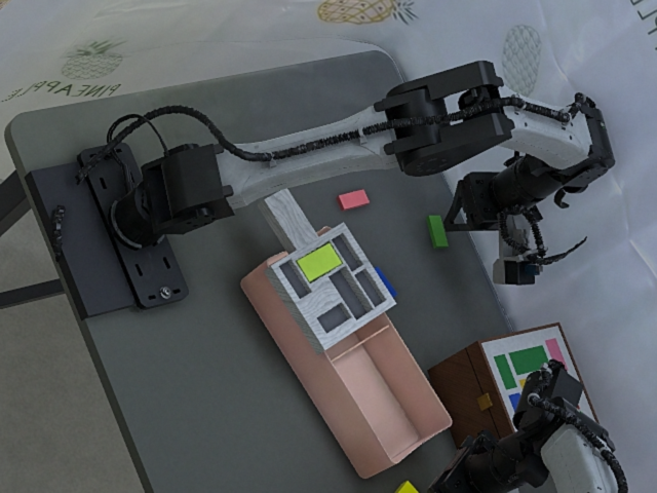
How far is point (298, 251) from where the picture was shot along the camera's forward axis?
2434 mm

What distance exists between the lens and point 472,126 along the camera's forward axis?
226.8 cm

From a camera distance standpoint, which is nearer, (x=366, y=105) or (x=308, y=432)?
(x=308, y=432)

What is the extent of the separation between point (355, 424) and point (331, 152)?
0.339m

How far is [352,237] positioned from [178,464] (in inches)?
14.06

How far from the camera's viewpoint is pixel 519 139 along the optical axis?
2.340m

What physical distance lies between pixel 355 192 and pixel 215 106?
0.211 m

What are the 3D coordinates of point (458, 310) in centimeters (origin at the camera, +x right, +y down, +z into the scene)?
(16.5, 8.1, 265.3)

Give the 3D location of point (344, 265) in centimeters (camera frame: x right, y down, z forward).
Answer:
(1.9, 2.2, 246.4)

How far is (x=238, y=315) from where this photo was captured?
8.065 ft

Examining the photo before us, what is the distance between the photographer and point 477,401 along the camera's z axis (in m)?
2.515

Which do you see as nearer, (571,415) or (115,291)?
(571,415)

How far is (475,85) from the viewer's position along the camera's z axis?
228.0 cm

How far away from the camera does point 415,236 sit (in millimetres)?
2661

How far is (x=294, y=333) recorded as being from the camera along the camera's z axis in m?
2.442

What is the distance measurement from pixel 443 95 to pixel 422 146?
6.2cm

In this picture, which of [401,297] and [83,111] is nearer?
[83,111]
